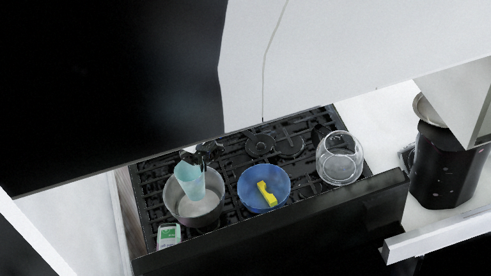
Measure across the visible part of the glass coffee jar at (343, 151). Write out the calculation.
Physical size ≈ 14.7 cm
Opposite edges: (315, 157), (363, 148)
Size in the image = √((363 - 315)² + (157 - 148)²) = 49 px
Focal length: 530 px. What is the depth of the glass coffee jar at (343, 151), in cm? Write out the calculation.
Depth = focal length × physical size / size in the image = 530 × 14.7 / 49 = 159.0 cm
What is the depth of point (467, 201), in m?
1.66
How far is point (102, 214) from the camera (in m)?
1.56
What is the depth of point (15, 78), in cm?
70.6
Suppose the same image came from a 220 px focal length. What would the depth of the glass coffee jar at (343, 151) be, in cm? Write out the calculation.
Depth = focal length × physical size / size in the image = 220 × 14.7 / 49 = 66.0 cm
